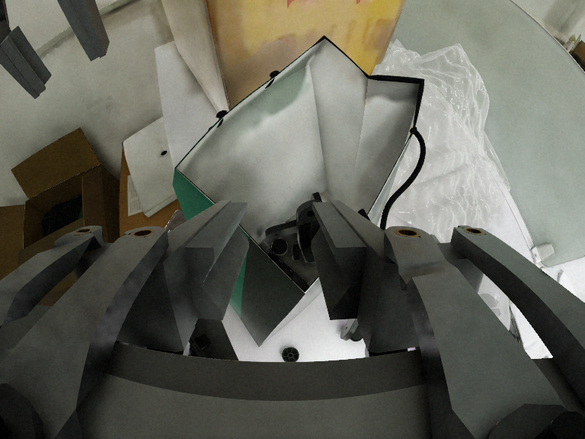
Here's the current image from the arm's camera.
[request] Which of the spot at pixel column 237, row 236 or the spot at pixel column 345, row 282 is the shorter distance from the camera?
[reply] The spot at pixel column 345, row 282
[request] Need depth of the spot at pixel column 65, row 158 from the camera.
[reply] 59 centimetres
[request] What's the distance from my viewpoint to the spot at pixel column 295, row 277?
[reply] 33 centimetres
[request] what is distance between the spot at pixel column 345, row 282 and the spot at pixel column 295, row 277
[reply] 27 centimetres
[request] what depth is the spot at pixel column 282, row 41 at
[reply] 26 centimetres
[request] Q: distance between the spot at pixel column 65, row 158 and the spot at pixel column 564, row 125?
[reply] 127 centimetres
